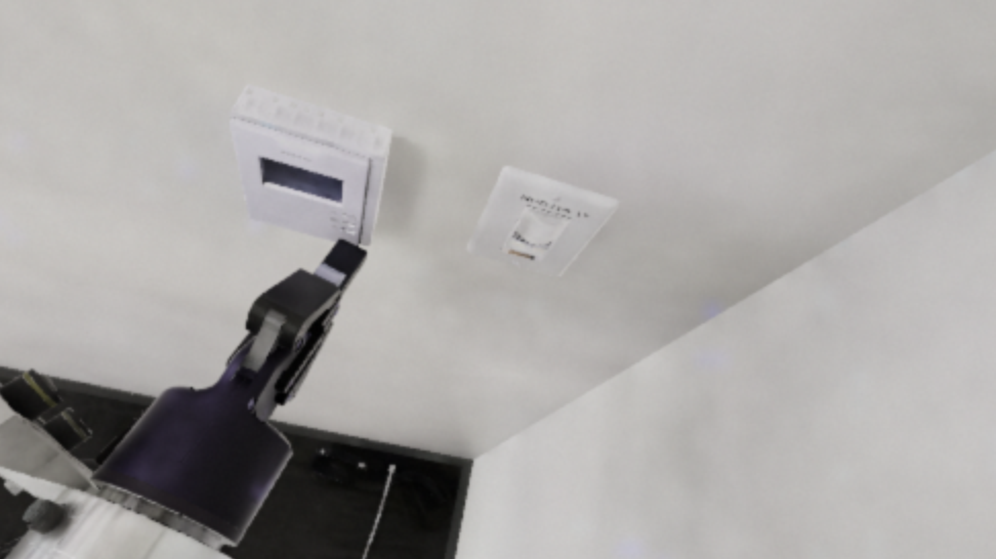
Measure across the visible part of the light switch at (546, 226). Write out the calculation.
Real size ≈ 7.7 cm
Endpoints: (485, 208), (590, 240)
Apparent size = √((590 - 485)² + (240 - 208)²) = 110 px
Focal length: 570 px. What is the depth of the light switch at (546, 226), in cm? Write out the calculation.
Depth = focal length × real size / apparent size = 570 × 7.7 / 110 = 39.9 cm
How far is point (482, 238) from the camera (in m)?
0.415
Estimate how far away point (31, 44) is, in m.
0.311
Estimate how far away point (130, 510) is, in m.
0.242
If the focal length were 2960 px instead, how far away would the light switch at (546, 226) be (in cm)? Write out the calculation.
Depth = focal length × real size / apparent size = 2960 × 7.7 / 110 = 207.2 cm
